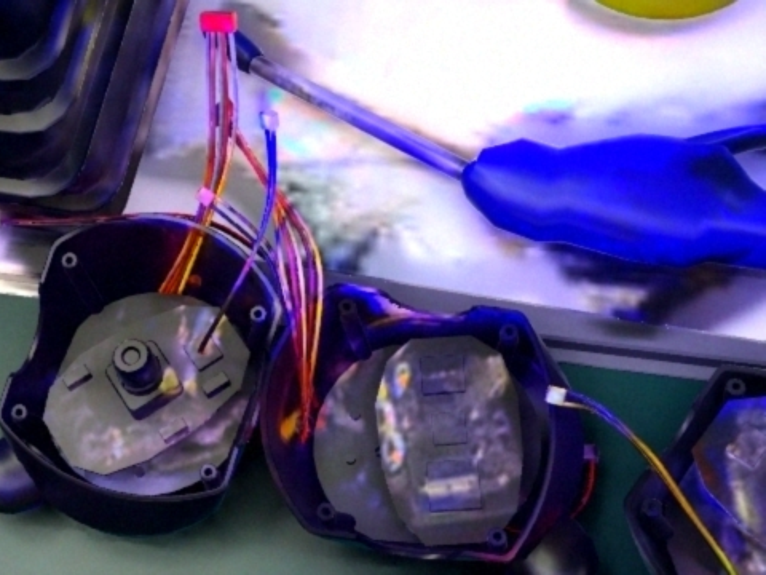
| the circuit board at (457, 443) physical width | 0.041 m |
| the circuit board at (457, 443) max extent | 0.063 m |
